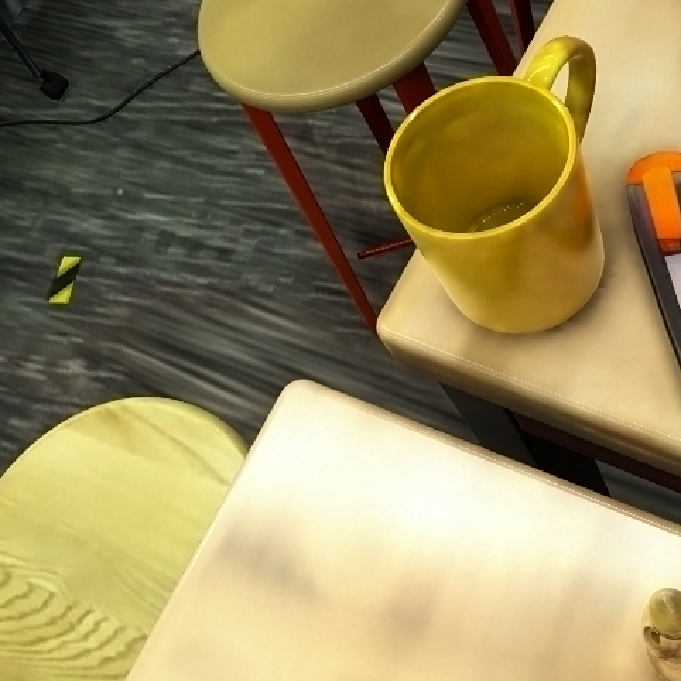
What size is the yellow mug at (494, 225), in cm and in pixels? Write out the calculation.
Physical size ~ 12.4 cm
Opposite edges: (488, 76), (499, 331)
Size in pixels = sqrt((499 - 488)**2 + (331 - 76)**2) = 255 px
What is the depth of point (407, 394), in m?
1.636
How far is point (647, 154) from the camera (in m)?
0.529
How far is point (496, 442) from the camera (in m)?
0.663
